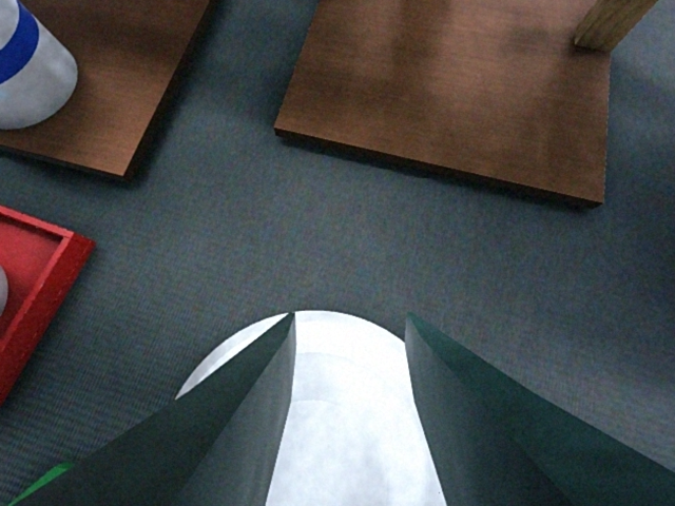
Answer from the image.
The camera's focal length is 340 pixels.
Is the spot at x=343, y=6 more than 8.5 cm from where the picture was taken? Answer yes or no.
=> Yes
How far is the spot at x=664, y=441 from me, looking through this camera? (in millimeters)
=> Around 132 mm
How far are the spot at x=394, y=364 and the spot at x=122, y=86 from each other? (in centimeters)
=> Around 17.7 cm
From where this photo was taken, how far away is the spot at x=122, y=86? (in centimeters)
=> Around 16.3 cm
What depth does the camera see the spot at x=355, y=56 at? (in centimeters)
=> Around 17.0 cm
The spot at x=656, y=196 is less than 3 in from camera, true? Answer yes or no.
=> No
